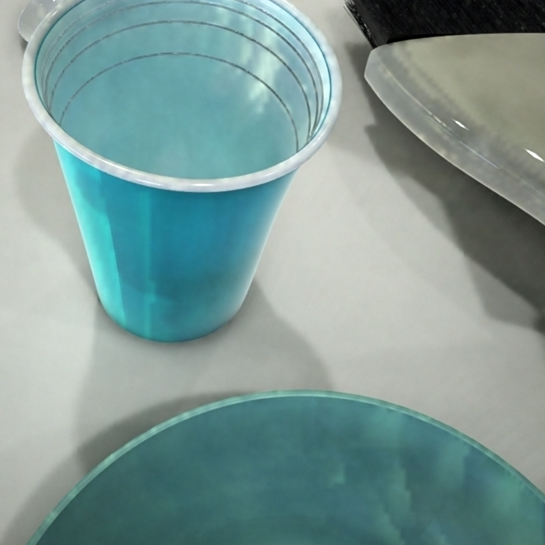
If I'm looking through this camera, how far away is the white plastic spoon at (x=28, y=26)?

The white plastic spoon at (x=28, y=26) sits 387mm from the camera.

How far are the brush at (x=486, y=106) and the white plastic spoon at (x=28, y=26) from each other?

Between the brush at (x=486, y=106) and the white plastic spoon at (x=28, y=26), the distance is 232mm.

Estimate the camera's range to the brush at (x=486, y=106).

From the viewpoint of this photo, the brush at (x=486, y=106) is 334mm away.

What's the as-the-crow-flies distance from the blue plastic cup at (x=165, y=114) to the spot at pixel (x=345, y=35)?

The direct distance between the blue plastic cup at (x=165, y=114) and the spot at pixel (x=345, y=35) works out to 176mm.

how far away is the spot at pixel (x=75, y=4) from the camera in this shot

The spot at pixel (x=75, y=4) lies at roughly 235mm from the camera.

Need to know the nearer one: the spot at pixel (x=92, y=23) or the blue plastic cup at (x=165, y=114).

Looking at the spot at pixel (x=92, y=23) and the blue plastic cup at (x=165, y=114), what sits nearer the lens is the spot at pixel (x=92, y=23).

Say whether the spot at pixel (x=345, y=35) is located less than 800mm from the camera that shot this. Reply YES or NO.

YES

How far are the spot at pixel (x=522, y=86) and the spot at pixel (x=65, y=220) from each other?

The straight-line distance between the spot at pixel (x=522, y=86) and the spot at pixel (x=65, y=220) is 214mm.

